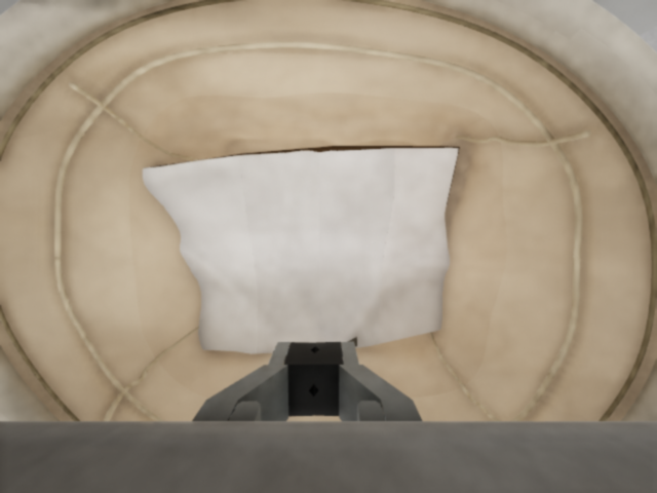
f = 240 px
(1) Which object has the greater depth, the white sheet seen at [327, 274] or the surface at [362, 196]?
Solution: the white sheet seen at [327, 274]
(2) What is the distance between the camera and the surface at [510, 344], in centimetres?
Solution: ~15.9 cm
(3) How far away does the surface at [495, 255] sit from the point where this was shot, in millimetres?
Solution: ~177 mm
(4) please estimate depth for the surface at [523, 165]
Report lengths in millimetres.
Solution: ~144 mm
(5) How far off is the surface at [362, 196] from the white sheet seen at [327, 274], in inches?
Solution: ~3.4 in
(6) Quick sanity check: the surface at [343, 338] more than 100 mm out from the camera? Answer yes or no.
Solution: yes
